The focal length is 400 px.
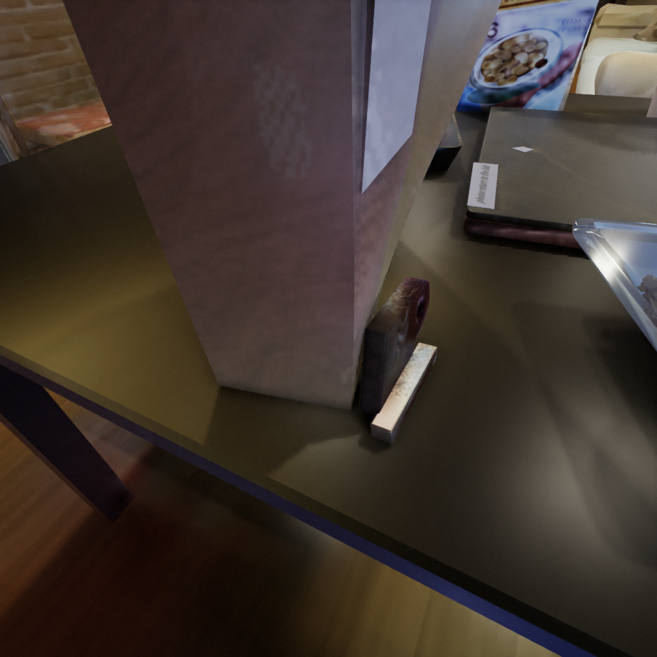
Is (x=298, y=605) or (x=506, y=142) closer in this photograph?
(x=506, y=142)

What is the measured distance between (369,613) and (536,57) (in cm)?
105.4

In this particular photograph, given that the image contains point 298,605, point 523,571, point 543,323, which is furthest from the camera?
point 298,605

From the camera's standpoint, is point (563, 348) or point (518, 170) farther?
point (518, 170)

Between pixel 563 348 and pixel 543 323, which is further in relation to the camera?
pixel 543 323

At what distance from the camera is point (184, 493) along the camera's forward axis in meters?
0.996

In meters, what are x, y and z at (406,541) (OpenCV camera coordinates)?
(0.039, 0.105, 0.196)

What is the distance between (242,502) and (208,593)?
19.6cm

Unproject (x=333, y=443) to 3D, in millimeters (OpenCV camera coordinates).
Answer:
(3, 69, 238)

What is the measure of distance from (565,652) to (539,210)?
0.352m

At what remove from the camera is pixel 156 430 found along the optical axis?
0.872 feet

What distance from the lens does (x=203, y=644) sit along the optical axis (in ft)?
2.532

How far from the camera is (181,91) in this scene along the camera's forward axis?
0.449ft

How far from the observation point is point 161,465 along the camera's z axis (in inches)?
41.56

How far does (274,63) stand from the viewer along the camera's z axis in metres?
0.118

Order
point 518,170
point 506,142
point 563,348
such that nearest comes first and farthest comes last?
point 563,348 < point 518,170 < point 506,142

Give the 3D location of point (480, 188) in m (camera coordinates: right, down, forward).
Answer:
(0.165, -0.151, 0.429)

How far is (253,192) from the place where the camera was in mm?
152

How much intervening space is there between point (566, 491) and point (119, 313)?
0.345 m

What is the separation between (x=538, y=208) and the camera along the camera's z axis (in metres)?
0.392

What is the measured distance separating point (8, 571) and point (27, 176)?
2.842 feet

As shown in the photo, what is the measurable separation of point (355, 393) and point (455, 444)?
69 mm

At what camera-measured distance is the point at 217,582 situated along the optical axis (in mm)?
849
